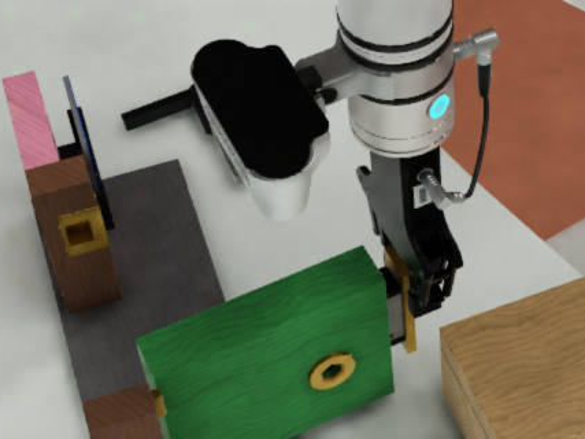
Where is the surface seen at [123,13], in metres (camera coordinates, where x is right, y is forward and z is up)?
(-0.131, 1.343, 0.160)

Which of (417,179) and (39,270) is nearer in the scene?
(417,179)

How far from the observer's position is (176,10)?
1.34 meters

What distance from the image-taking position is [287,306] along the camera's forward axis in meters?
0.99

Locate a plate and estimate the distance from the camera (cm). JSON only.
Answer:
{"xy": [91, 170], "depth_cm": 109.4}

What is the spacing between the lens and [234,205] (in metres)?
1.21

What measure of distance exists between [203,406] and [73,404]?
0.14 metres

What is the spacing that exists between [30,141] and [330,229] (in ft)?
0.73

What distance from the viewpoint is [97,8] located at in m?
1.35

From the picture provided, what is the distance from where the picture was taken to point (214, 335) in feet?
3.21

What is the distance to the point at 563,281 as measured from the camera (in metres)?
1.14

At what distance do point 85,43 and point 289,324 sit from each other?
0.42 m

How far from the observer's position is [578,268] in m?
1.70

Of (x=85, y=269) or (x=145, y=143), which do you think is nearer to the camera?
(x=85, y=269)

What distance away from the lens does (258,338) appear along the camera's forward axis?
0.98 m

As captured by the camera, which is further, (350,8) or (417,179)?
(417,179)

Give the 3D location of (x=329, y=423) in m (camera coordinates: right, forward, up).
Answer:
(0.023, 1.086, -0.128)

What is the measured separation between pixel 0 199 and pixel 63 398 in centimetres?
18.3
